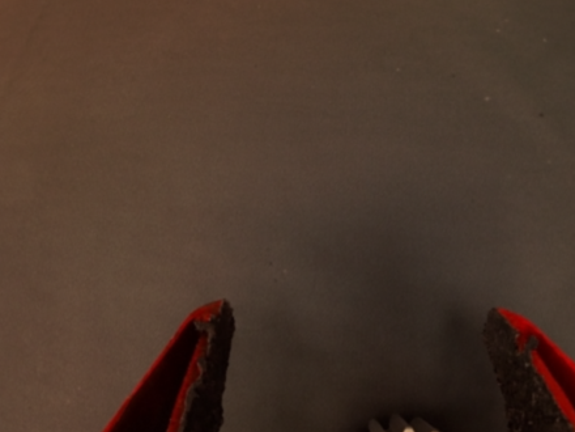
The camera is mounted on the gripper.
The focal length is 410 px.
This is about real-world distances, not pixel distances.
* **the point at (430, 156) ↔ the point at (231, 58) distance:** 10.2cm
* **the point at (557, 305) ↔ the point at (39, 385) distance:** 21.9cm
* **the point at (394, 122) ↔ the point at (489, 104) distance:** 4.8cm
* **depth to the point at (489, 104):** 16.4cm
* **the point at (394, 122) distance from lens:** 16.4cm
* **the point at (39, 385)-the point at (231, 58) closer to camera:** the point at (39, 385)
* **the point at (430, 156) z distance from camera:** 15.8cm
